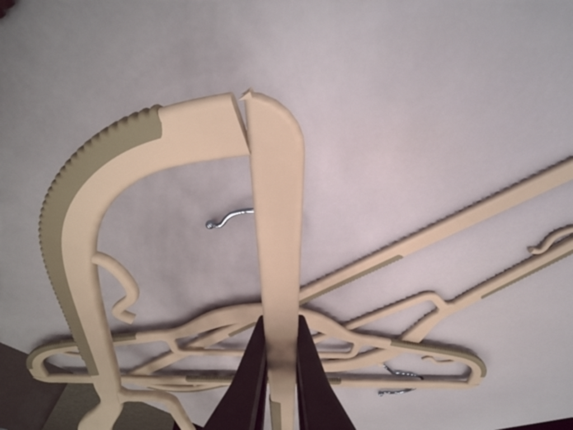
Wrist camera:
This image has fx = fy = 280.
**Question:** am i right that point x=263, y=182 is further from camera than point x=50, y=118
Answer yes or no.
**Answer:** No

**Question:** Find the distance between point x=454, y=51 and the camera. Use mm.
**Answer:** 110mm

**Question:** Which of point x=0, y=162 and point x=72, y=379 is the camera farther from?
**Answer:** Point x=72, y=379

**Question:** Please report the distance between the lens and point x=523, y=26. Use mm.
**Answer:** 105mm

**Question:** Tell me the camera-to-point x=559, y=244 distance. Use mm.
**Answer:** 171mm

